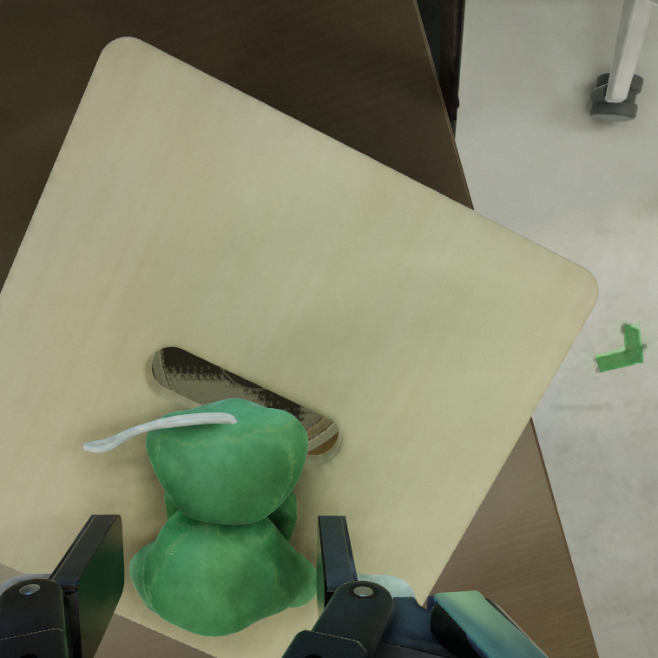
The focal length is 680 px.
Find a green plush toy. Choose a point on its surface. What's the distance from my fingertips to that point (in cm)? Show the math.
Where the fingertips would meet: at (221, 548), depth ≈ 18.4 cm
Green plush toy: at (210, 548), depth ≈ 16.7 cm
Forward = object depth − fingertip depth = 16.7 − 18.4 = -1.7 cm
Right of the fingertips ≈ -0.1 cm
Down from the fingertips ≈ -0.5 cm
Straight-line distance = √(forward² + right² + down²) = √((-1.7)² + (-0.1)² + (-0.5)²) = 1.8 cm
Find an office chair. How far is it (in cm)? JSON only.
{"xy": [612, 104], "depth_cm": 90.6}
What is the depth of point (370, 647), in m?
0.117
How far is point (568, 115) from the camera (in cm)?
96.2
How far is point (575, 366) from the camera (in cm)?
103.0
